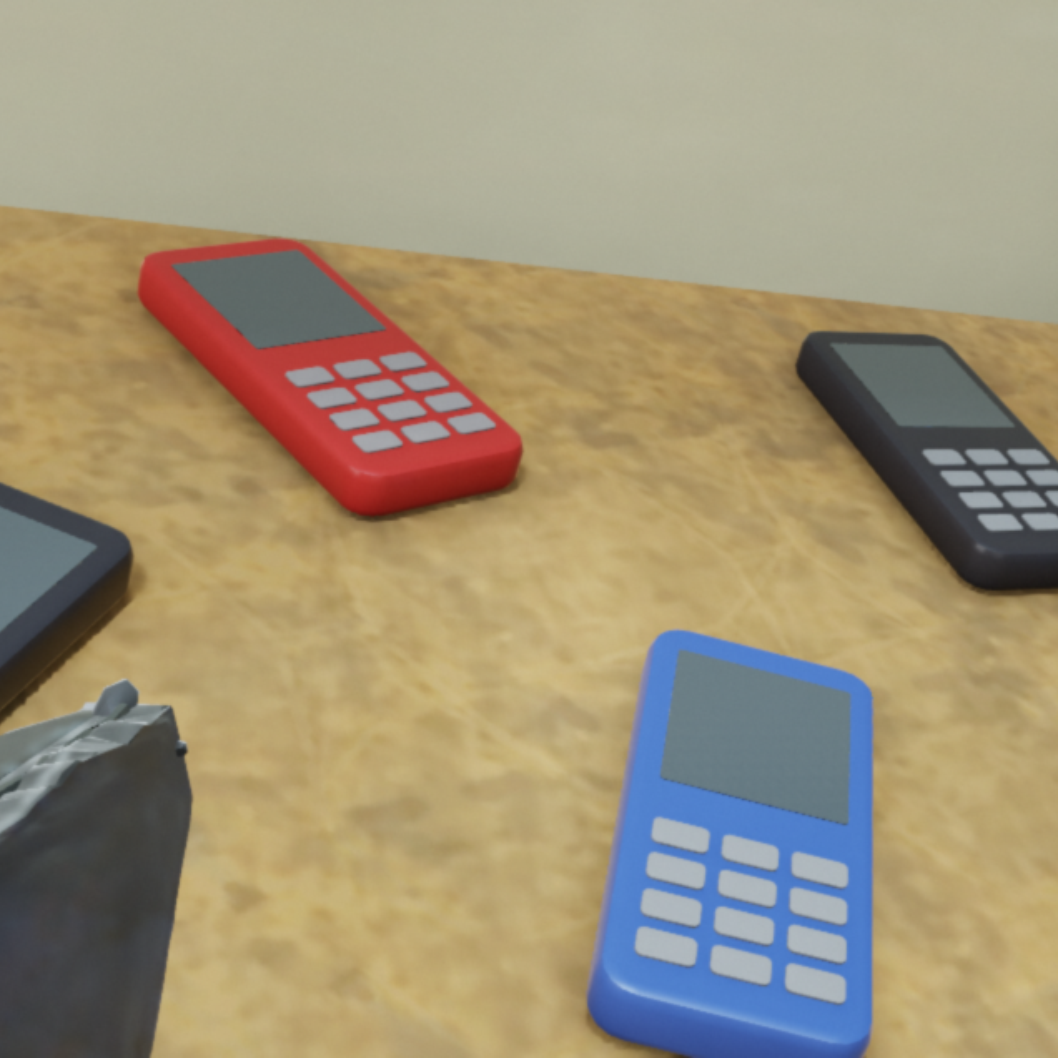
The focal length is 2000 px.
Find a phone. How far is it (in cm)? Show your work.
Position in the image: (722, 864)
Endpoints: (613, 830), (873, 875)
Span in the image = sqrt((873 - 613)^2 + (875 - 830)^2) = 264 px
True span ≈ 5.0 cm
Depth = focal length * true span / span in the image = 2000 * 5.0 / 264 = 37.9 cm
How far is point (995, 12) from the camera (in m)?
0.631
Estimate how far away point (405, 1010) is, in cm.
34.1
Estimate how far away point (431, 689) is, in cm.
41.6
